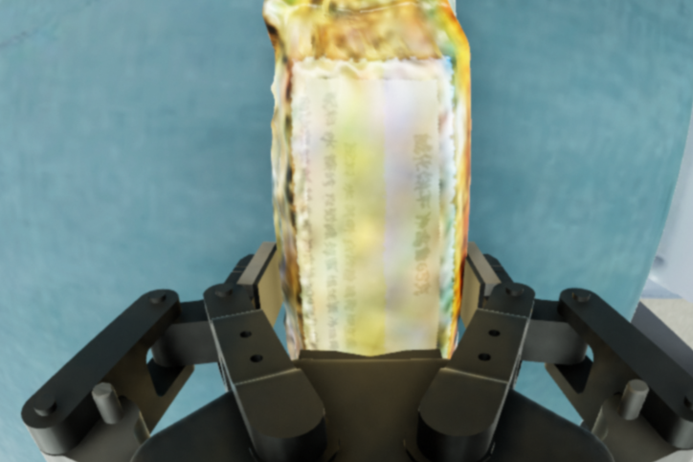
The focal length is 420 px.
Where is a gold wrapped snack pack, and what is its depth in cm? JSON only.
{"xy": [358, 99], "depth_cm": 11.1}
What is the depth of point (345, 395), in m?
0.07
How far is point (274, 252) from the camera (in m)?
0.14
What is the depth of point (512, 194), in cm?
20.2
